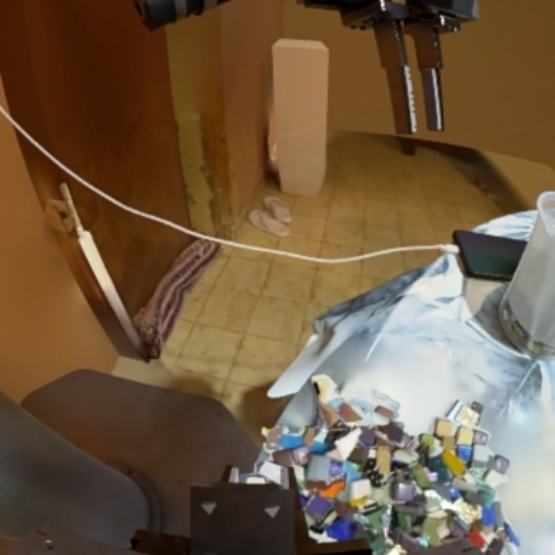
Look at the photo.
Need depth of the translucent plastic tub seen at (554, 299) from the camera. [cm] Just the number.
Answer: 18.7
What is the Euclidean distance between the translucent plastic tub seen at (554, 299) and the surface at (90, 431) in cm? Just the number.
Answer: 75.0
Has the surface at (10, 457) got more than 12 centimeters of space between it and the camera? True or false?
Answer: True
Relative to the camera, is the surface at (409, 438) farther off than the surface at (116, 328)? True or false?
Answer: False
